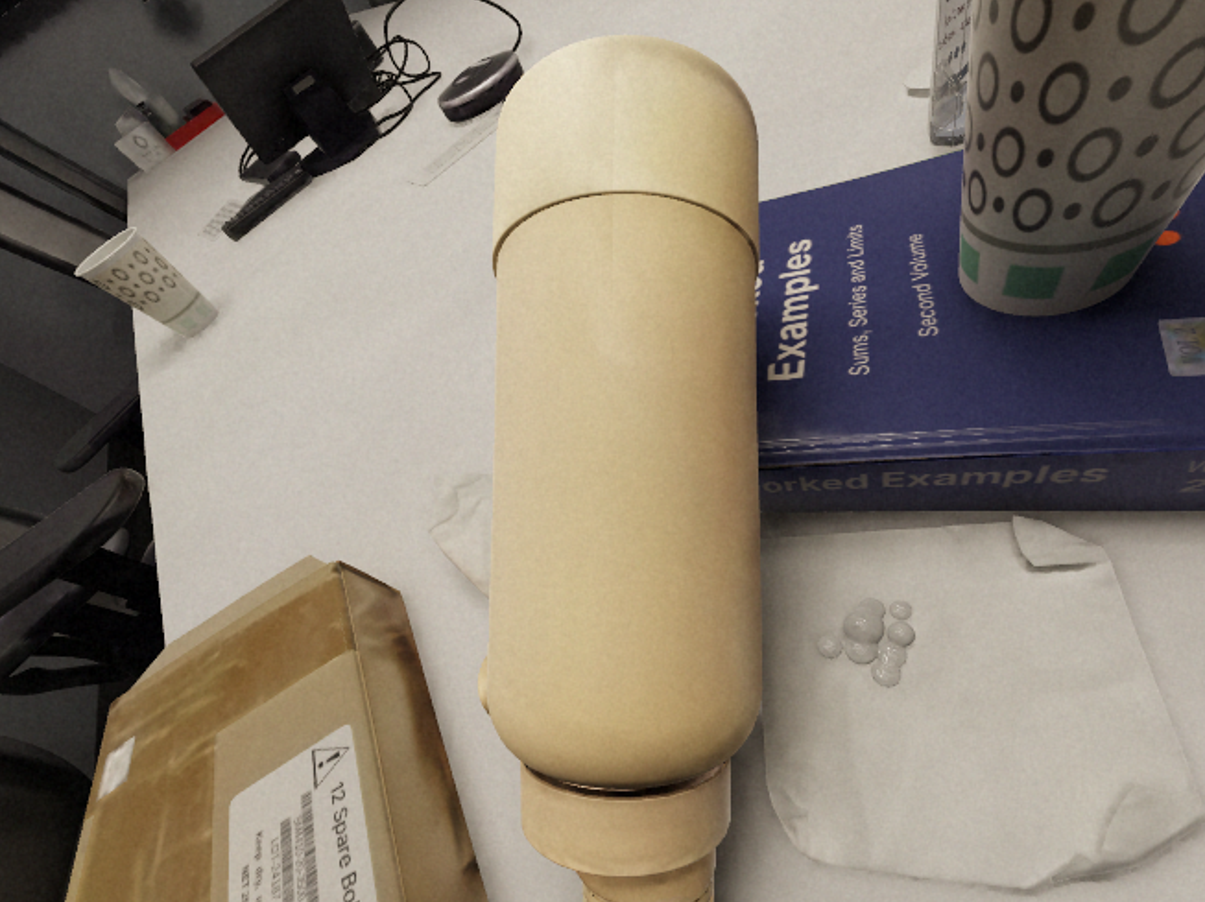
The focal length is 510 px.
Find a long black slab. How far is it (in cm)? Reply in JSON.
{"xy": [237, 229], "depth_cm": 86.6}
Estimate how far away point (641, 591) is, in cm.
13.0
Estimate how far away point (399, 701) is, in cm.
23.0
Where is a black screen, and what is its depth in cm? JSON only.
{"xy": [298, 37], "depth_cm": 79.0}
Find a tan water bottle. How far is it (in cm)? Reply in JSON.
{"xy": [639, 214], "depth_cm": 13.8}
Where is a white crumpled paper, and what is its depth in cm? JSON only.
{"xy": [971, 742], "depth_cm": 16.7}
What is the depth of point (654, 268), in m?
0.137
